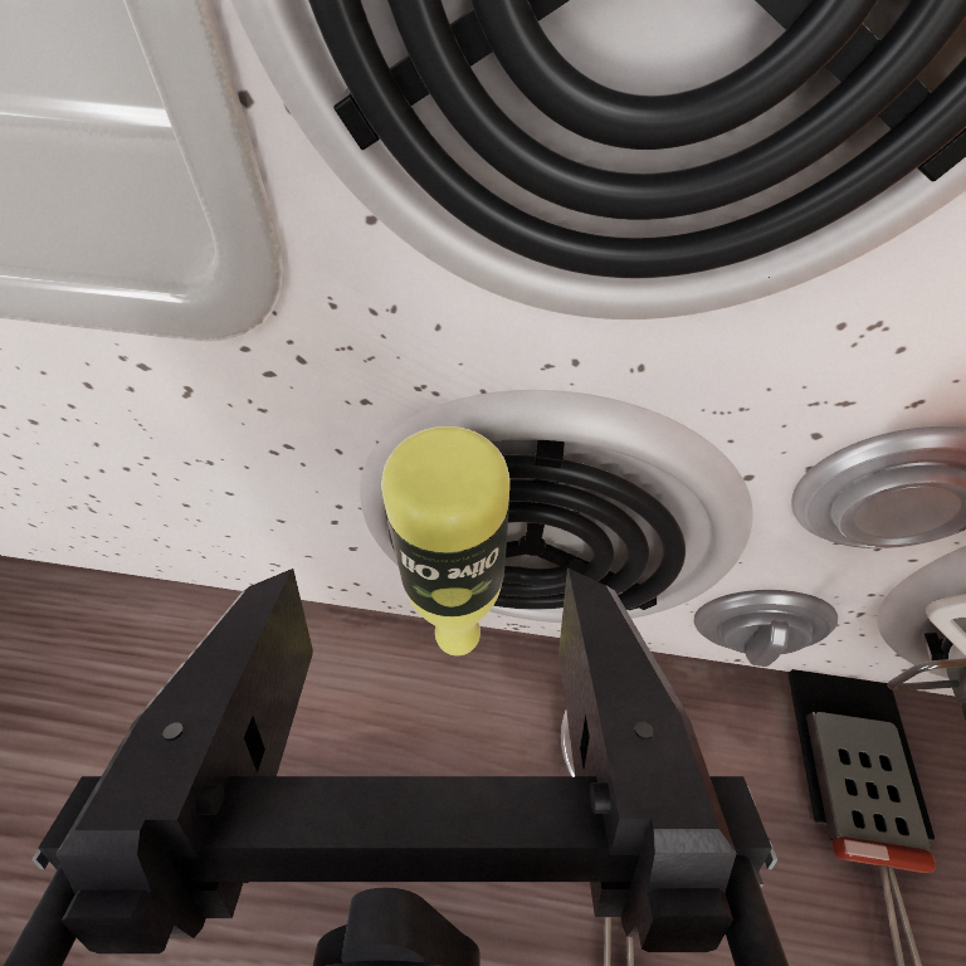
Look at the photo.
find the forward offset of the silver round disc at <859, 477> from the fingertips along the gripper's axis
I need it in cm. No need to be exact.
Roughly 5 cm
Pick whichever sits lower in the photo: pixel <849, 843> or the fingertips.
Pixel <849, 843>
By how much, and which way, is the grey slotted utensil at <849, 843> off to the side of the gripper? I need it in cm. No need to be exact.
Right by 16 cm
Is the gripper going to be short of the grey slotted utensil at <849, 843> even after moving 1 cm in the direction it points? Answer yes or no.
Yes
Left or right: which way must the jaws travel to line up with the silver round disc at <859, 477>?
Right
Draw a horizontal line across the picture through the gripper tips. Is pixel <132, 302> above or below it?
Above
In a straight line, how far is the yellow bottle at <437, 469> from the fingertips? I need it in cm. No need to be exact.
Roughly 3 cm
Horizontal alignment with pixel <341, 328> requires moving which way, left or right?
Left
